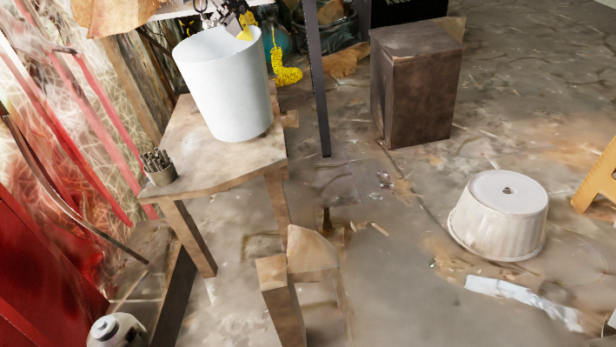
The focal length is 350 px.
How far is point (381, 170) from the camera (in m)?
1.457
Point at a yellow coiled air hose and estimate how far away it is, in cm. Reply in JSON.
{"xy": [274, 56], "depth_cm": 203.0}
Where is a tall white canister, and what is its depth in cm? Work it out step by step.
Location: (233, 113)
Edges: (209, 28), (260, 133)
Apparent size = √((260 - 209)² + (133 - 28)²) = 117 px
Actual size ≈ 30.2 cm
Distance = focal length × actual size / apparent size = 350 × 30.2 / 117 = 90.3 cm
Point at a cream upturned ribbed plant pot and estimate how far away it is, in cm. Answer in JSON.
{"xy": [510, 223], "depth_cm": 98.8}
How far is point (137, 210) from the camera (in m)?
1.189
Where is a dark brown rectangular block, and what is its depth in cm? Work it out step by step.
Location: (398, 96)
Edges: (416, 22), (419, 144)
Apparent size = √((419 - 416)² + (144 - 22)²) = 122 px
Actual size ≈ 52.7 cm
Distance = focal length × actual size / apparent size = 350 × 52.7 / 122 = 151.2 cm
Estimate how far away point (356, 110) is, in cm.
183.7
